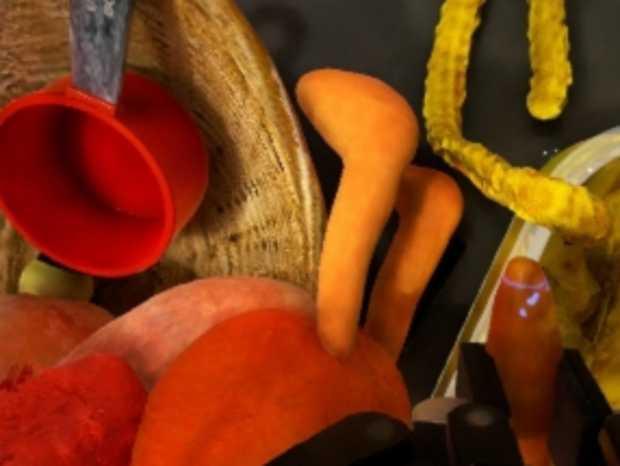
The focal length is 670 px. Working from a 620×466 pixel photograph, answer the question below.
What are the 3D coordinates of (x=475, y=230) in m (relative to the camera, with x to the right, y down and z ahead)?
(0.061, -0.001, 0.242)

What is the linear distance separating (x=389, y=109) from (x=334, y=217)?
0.03m

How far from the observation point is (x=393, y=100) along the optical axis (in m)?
0.18

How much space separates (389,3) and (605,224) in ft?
0.36

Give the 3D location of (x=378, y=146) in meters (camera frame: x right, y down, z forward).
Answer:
(0.018, -0.023, 0.175)

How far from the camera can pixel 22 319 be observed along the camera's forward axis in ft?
0.70

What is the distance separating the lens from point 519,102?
0.757ft

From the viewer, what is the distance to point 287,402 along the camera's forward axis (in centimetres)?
15.2

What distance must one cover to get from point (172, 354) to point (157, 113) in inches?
2.93

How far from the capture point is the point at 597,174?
0.567 feet

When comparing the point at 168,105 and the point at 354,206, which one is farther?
the point at 168,105

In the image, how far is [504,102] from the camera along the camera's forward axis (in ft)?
0.76

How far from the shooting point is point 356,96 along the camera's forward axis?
0.18 metres

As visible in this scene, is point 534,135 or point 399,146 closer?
point 399,146

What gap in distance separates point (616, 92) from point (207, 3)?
14.2 centimetres

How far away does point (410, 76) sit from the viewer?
234 millimetres

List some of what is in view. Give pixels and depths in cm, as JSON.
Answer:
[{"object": "red measuring cup", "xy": [89, 159], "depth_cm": 24.0}]

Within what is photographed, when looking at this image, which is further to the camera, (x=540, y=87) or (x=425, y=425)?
(x=540, y=87)
